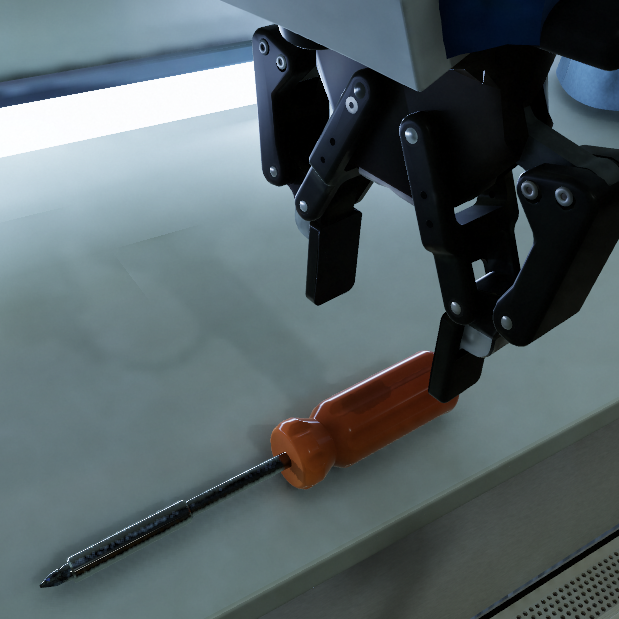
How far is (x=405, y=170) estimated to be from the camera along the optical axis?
24.9cm

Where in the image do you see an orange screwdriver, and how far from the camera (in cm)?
[359,424], 33.4 cm

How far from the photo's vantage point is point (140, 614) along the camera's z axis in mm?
292

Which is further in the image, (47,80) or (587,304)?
(47,80)

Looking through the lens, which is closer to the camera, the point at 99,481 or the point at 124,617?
the point at 124,617

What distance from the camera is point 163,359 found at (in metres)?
0.395

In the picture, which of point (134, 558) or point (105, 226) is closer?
point (134, 558)

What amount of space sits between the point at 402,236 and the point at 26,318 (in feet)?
0.737

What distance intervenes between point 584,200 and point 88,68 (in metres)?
0.423

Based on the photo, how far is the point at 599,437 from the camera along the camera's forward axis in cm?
44.2

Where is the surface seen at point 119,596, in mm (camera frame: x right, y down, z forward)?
(-69, 103, 297)

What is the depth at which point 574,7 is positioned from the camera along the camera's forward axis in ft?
0.362

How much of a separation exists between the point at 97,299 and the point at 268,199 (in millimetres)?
142

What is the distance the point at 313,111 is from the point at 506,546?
278 millimetres

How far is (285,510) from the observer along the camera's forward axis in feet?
1.086

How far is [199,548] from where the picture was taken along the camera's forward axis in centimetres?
31.4

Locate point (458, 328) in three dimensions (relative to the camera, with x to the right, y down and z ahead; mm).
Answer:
(48, 6, 261)

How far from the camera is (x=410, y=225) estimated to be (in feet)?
1.659
